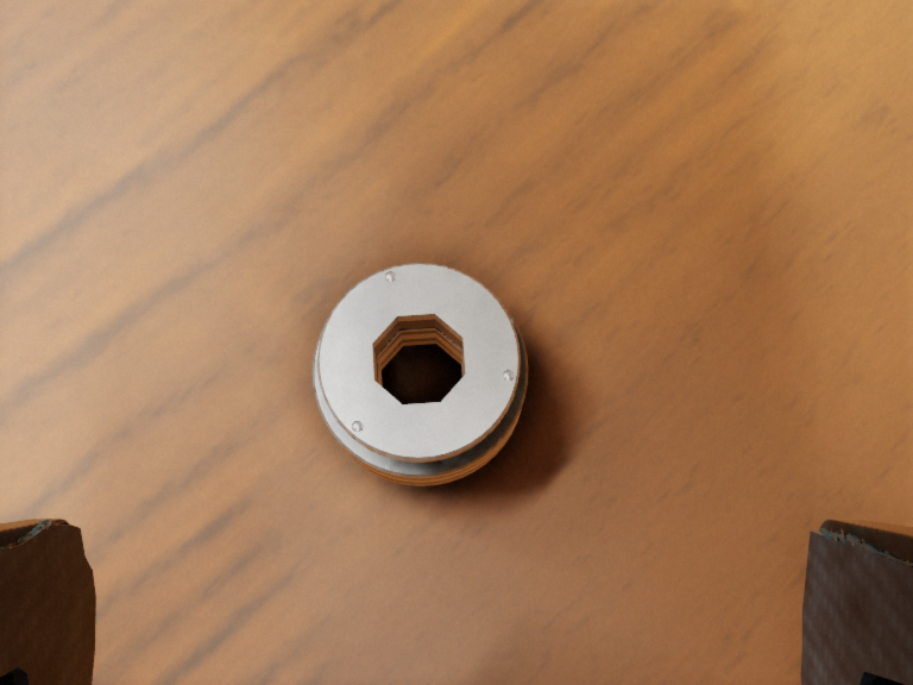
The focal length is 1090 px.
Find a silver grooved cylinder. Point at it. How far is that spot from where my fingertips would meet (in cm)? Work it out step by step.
Where the fingertips would meet: pixel (445, 594), depth ≈ 9.0 cm
Silver grooved cylinder: pixel (484, 324), depth ≈ 13.2 cm
Ahead = object depth − fingertip depth = 13.2 − 9.0 = 4.2 cm
Right of the fingertips ≈ 0.4 cm
Down from the fingertips ≈ -2.3 cm
Distance = √(ahead² + right² + down²) = √(4.2² + 0.4² + (-2.3)²) = 4.8 cm
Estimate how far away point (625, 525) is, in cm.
14.1
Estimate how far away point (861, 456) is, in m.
0.143
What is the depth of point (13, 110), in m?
0.156
